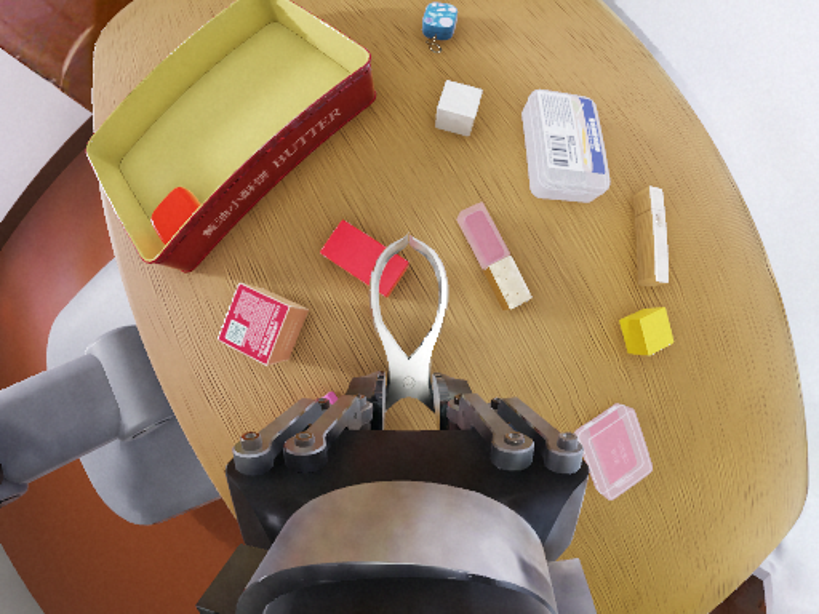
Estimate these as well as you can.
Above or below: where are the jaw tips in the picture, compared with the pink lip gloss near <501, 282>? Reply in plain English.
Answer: The jaw tips appear below the pink lip gloss near <501, 282> in the picture.
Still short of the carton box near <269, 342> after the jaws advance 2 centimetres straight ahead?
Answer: yes
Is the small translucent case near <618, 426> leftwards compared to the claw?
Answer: no
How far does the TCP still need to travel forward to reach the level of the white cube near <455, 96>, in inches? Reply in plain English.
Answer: For the fingertips to be even with the white cube near <455, 96>, the arm must advance 3.3 inches.
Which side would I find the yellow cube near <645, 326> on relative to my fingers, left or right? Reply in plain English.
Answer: The side of the gripper that the yellow cube near <645, 326> is on is the right.
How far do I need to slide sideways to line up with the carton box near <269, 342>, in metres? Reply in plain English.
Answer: Seen from the wrist camera, the carton box near <269, 342> is offset from the fingertips by 0.093 metres to the left.
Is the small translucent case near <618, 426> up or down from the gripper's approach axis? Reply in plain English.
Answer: To aim directly at the small translucent case near <618, 426>, the end effector must shift, in its own frame, down.
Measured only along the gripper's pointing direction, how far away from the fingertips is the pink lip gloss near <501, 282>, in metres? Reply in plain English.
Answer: Depth-wise, along the approach, the pink lip gloss near <501, 282> lies in front of the fingers by 0.069 metres.
